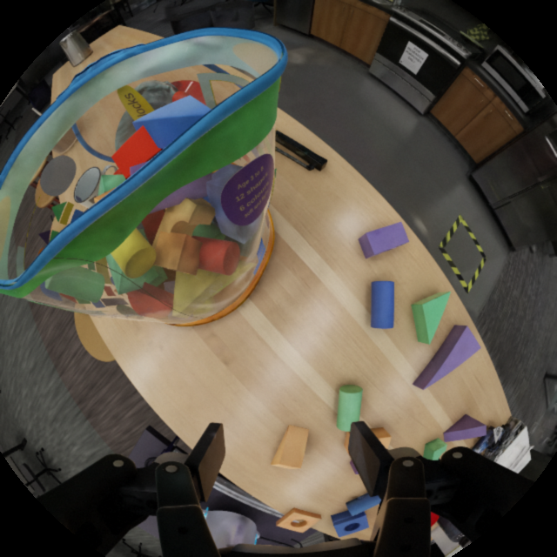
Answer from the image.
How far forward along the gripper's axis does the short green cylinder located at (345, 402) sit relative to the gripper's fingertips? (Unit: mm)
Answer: Roughly 223mm
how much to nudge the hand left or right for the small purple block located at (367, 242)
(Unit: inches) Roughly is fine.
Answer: Right by 5in
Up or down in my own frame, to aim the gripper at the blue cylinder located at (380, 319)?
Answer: Up
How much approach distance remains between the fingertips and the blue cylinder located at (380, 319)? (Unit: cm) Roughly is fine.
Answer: Roughly 22cm
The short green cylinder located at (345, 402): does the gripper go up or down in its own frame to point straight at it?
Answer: Down
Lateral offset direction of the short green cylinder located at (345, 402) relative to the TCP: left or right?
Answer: Right
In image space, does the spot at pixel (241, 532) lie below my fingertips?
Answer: Yes
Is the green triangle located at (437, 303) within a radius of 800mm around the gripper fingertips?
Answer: Yes
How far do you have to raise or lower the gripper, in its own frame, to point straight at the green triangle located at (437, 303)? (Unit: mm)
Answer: Up by 67mm
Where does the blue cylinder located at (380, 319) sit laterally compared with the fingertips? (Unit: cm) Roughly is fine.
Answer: Right by 15cm
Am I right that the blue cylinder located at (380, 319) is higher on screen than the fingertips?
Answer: Yes
